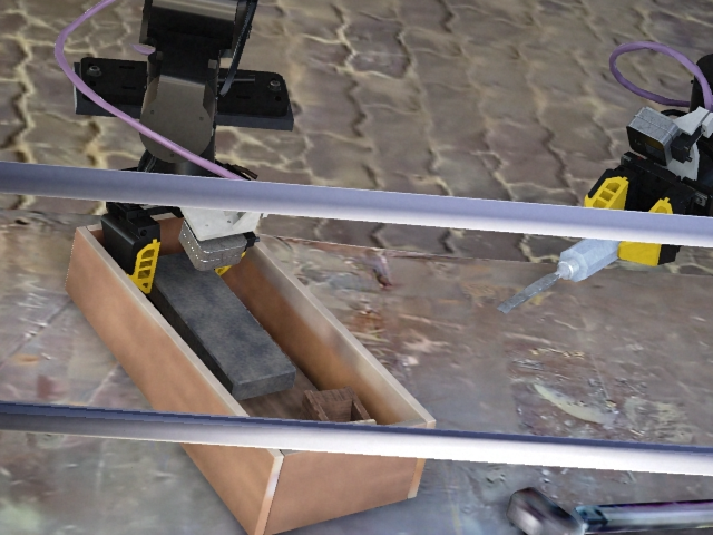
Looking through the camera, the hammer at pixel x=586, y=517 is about 1.8 m away.
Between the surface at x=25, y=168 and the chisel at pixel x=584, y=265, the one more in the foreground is the surface at x=25, y=168.
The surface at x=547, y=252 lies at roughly 3.6 m from the camera.
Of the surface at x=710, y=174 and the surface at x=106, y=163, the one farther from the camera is the surface at x=106, y=163.
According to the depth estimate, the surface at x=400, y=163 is 3.8 m from the camera.
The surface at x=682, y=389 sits 2.0 m from the camera.
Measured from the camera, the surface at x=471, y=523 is 1.8 m away.
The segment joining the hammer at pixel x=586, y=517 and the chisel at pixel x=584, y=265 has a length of 0.3 m.
